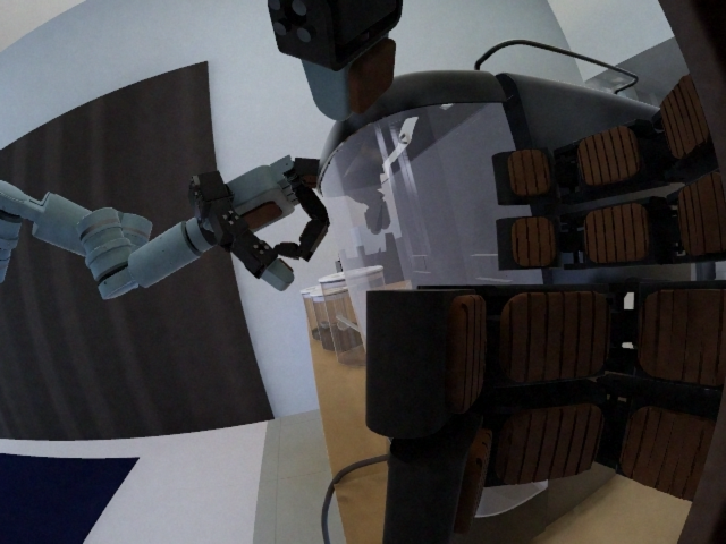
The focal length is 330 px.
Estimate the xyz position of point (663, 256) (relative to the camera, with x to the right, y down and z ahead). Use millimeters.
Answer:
(91, -5, 70)

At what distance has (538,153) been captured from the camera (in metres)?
0.104

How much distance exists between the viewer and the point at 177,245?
1.074 feet

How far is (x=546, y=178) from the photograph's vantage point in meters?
0.104

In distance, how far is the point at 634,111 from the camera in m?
0.142

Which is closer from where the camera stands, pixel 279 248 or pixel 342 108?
pixel 342 108

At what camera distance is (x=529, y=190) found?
10.6 cm

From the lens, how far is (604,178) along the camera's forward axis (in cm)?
8.5

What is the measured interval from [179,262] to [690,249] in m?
0.410

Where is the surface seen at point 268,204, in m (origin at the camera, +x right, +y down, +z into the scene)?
(-0.099, -0.070, 0.328)

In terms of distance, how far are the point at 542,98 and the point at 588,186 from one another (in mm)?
59

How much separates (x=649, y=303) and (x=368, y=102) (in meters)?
0.085

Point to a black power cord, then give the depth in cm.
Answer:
[326,537], 25.5 cm

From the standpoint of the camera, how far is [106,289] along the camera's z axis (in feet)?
1.032

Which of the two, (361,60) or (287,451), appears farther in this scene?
(287,451)

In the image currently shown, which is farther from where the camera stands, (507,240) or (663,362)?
(507,240)

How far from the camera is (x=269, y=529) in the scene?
100.7 cm

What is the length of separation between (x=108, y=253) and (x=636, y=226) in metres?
0.461
